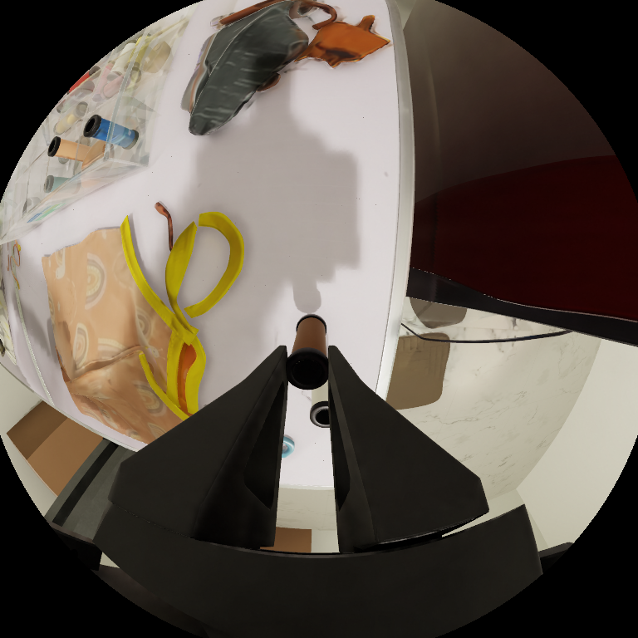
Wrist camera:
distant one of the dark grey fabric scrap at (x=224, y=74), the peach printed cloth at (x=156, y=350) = peach printed cloth
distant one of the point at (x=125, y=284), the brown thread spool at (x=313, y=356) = point at (x=125, y=284)
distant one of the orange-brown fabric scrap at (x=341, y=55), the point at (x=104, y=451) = point at (x=104, y=451)
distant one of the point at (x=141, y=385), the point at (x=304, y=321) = point at (x=141, y=385)
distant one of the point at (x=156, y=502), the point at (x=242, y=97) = point at (x=242, y=97)
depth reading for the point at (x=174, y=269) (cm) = 14.7
